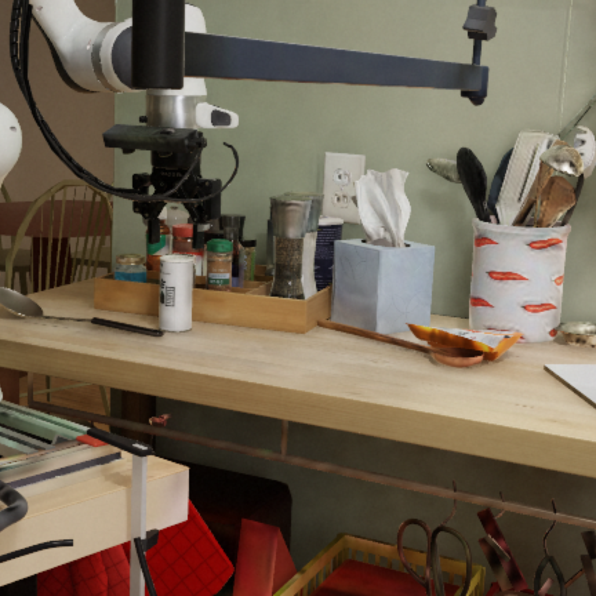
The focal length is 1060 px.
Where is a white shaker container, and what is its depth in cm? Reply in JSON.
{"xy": [180, 304], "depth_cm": 157.6}
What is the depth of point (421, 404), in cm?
126.8
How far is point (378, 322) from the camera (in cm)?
160.4
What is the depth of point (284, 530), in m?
1.80
